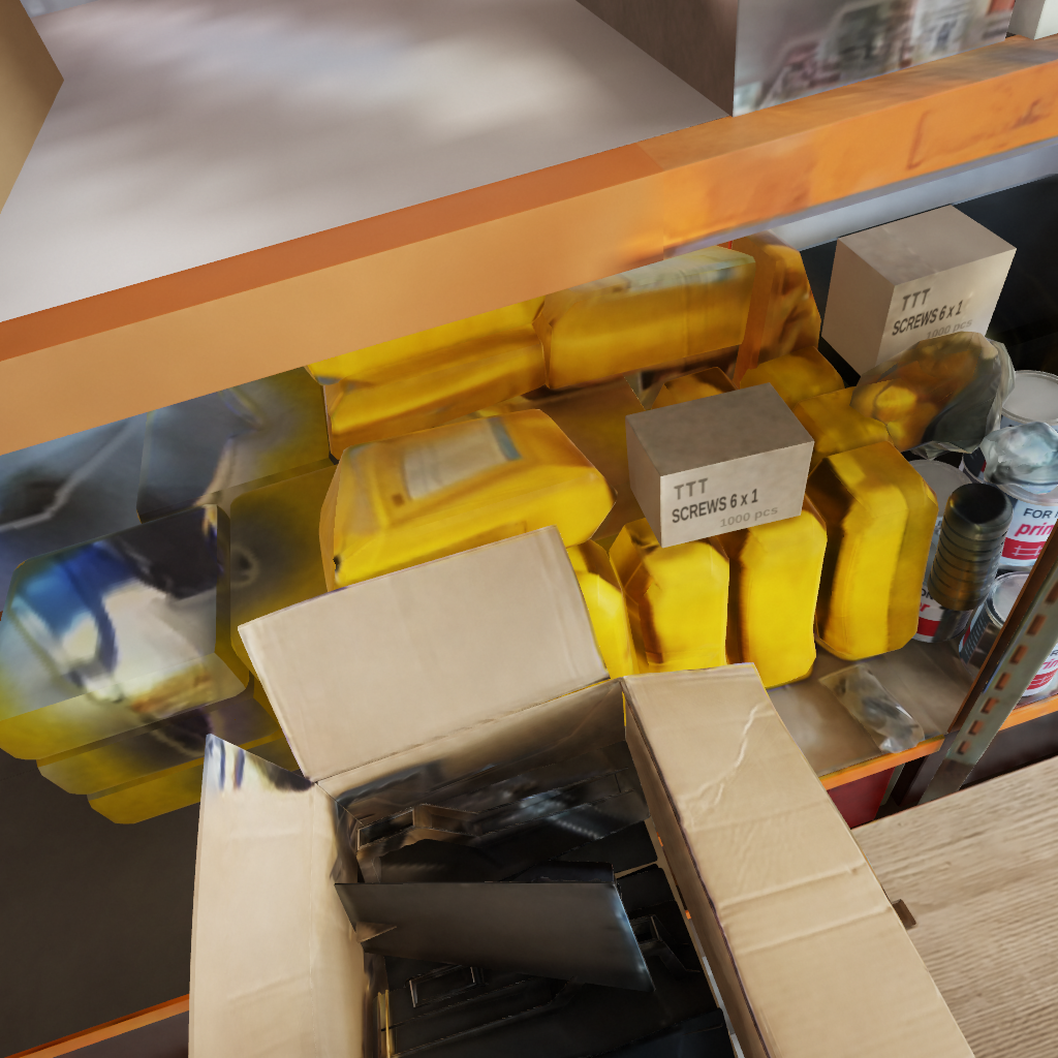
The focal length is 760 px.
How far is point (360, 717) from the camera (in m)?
0.725
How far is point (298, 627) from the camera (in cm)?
70.5
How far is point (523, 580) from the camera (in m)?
0.717
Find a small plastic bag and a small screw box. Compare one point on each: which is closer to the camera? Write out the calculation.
Small plastic bag: at (867, 704), depth ≈ 91.5 cm
Small screw box: at (766, 465), depth ≈ 72.2 cm
Depths: 72.2 < 91.5
Closer to the camera: small screw box
